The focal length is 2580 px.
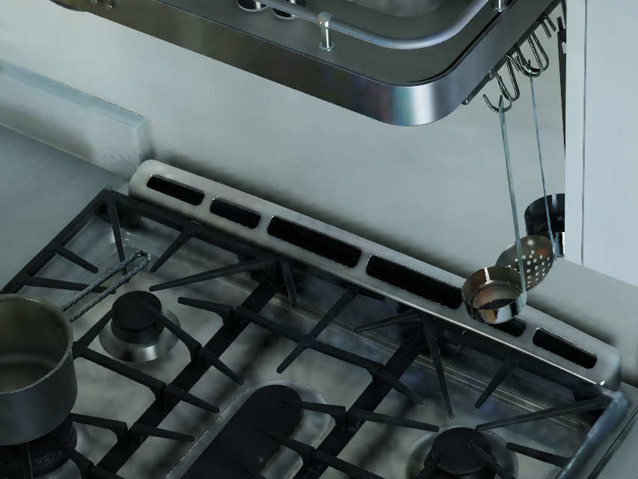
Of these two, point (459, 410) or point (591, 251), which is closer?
point (591, 251)

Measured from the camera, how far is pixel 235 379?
312.4 centimetres

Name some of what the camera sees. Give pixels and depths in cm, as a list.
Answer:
- steel saucepan (12,376): 313.7 cm
- steel ladle (491,293): 270.9 cm
- steel slotted skimmer (529,243): 274.9 cm

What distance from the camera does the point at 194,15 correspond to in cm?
242.2

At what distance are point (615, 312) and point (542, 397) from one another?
0.14m

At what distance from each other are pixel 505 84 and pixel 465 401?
0.43 m

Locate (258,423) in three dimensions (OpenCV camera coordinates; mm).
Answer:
(-73, 223, 3132)

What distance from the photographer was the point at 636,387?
3175 mm

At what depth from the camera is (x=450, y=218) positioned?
10.427 feet

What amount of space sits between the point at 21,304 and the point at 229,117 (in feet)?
1.29

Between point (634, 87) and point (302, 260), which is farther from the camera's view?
point (302, 260)

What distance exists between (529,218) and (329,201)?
0.55m

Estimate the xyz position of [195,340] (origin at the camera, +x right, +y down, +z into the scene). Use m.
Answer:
(-0.151, 0.124, 3.173)

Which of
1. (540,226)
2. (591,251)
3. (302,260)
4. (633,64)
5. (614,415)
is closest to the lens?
(633,64)

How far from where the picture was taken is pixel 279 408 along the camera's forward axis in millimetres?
3148

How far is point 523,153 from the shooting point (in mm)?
3029

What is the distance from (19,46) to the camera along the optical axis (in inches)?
136.43

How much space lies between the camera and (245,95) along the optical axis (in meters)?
3.26
